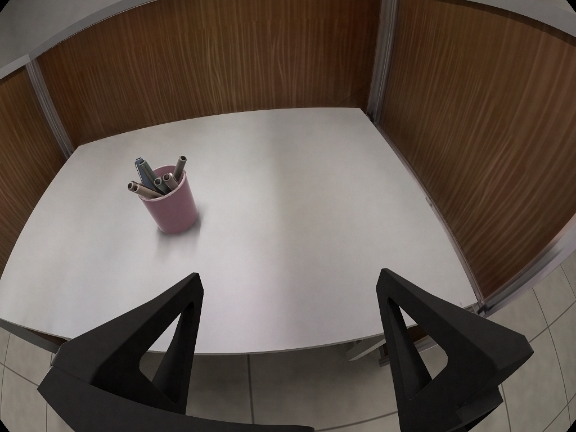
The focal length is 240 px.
> What's the distance from my viewpoint to the surface at (371,421) (cm)? Roughly is fine.
69
> Which one is more in the foreground, the surface at (184,315) or the pink pen holder cup at (174,219)?
surface at (184,315)
> Is it the surface at (197,350) or the surface at (332,265) that's closer to the camera?
surface at (197,350)
> Find the distance between the surface at (382,411) and the camera. I need it in cm. Roughly is fine.
72
> Say the depth of the surface at (358,154). I need it in cm. Roughly is fine.
57
> Tell me the distance from the viewpoint to the surface at (229,297). I need it in cm. Roughly is fine.
34
